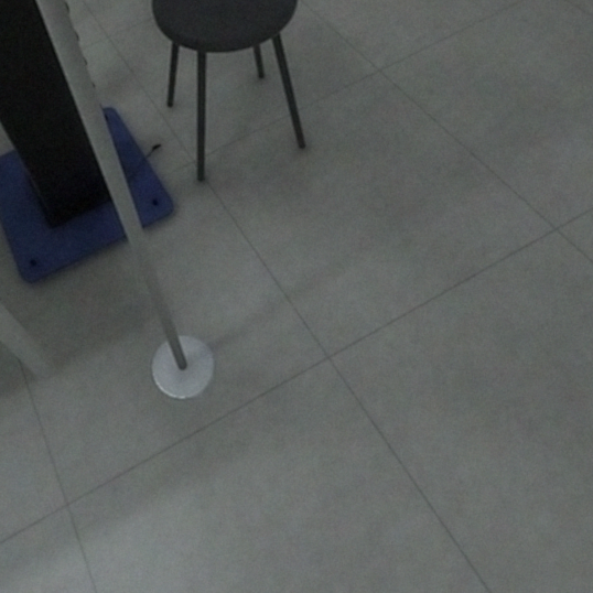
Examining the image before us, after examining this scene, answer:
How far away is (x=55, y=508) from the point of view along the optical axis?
3.919 feet

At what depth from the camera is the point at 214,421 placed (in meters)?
1.282

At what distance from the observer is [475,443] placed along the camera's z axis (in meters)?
1.308

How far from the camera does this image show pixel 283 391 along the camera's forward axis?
4.319ft

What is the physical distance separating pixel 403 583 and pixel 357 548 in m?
0.083

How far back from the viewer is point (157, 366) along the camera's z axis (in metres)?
1.303

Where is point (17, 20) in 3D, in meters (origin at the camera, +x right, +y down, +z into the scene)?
(-0.477, -0.475, 0.881)

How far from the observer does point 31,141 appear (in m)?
1.136

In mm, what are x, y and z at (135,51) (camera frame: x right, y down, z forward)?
(-492, -766, 1693)

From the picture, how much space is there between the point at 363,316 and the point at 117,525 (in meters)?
0.649

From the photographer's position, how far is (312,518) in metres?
1.233

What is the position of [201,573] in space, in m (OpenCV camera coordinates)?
(-0.186, 0.476, 1.182)

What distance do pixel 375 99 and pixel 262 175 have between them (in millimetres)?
395

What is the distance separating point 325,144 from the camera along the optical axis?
1573 mm

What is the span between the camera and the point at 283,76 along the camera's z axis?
133.2 cm

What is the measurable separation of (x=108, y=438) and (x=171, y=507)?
0.585 feet

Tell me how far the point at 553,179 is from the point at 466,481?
0.733m
